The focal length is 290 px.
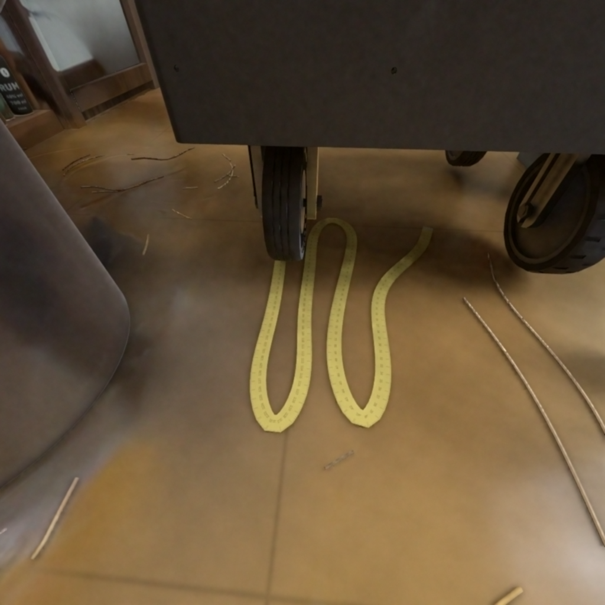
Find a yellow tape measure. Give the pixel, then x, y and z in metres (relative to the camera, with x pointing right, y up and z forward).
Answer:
(336, 368), at (0.040, -0.077, 0.335)

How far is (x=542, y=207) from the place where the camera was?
0.36 meters

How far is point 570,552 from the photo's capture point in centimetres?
22.7

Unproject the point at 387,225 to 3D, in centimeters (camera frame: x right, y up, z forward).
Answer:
(16.1, 14.6, 54.3)

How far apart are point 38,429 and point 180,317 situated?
0.18 metres

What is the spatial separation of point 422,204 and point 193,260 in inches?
18.30

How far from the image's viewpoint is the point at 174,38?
0.703ft

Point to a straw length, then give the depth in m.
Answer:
(594, 520), 0.238 m

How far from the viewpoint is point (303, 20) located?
0.20 metres

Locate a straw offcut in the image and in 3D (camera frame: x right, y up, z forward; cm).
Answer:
(64,502), at (-20.6, -17.3, 24.8)

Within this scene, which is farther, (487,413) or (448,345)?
(448,345)

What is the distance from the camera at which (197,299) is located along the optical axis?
0.41 m

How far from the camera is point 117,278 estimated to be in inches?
17.56

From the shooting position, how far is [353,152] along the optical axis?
0.79 meters

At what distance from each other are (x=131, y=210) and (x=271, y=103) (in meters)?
0.47

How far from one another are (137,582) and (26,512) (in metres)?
0.12

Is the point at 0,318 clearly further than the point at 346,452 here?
No

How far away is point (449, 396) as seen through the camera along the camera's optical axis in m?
0.31

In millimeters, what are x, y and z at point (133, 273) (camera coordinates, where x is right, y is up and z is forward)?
(-268, 46, 454)

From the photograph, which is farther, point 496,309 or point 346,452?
point 496,309

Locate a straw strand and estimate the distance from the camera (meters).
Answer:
(574, 381), 0.322 meters
